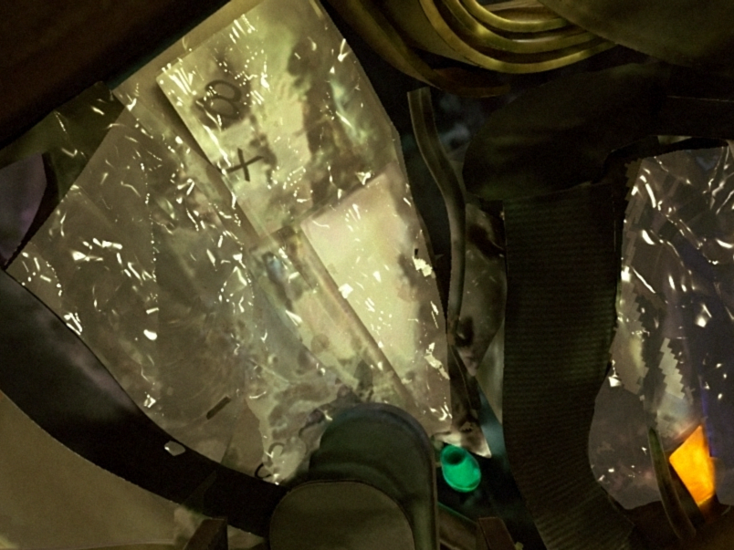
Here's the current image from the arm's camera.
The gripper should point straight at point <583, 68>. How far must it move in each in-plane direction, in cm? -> right 8.5 cm; up 15.4 cm
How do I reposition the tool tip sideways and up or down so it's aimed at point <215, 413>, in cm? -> left 4.4 cm; up 3.5 cm
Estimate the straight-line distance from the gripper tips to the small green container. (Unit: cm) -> approx. 7.5 cm
